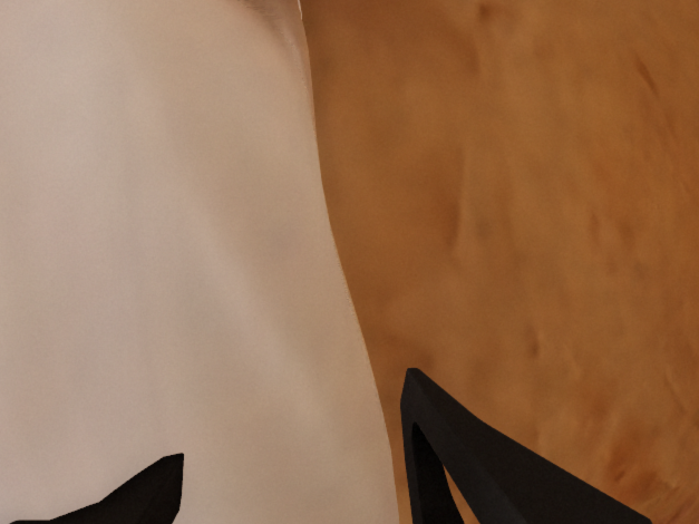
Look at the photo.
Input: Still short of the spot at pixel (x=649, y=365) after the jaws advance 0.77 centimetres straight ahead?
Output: Yes.
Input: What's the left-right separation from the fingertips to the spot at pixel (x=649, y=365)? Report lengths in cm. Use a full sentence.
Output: In the left-right direction, the spot at pixel (x=649, y=365) is displaced from the claw by 14.1 centimetres to the right.
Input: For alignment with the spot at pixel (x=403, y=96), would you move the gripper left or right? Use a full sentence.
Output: To grasp the spot at pixel (x=403, y=96), the jaws have to slide right.
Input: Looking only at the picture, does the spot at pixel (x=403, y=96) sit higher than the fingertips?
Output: Yes.
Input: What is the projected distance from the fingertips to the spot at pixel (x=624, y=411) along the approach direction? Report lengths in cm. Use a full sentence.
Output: Looking down the gripper's axis, the fingertips are behind the spot at pixel (x=624, y=411) by 1.0 centimetres.
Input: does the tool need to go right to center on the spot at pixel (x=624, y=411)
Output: Yes.
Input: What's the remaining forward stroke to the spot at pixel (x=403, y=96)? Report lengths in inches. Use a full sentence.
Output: The forward distance from the fingertips along the approach axis to the spot at pixel (x=403, y=96) is 2.1 inches.
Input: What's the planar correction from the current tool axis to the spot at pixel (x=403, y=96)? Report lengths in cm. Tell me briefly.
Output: It's 2.7 centimetres to the right and 7.2 centimetres up.
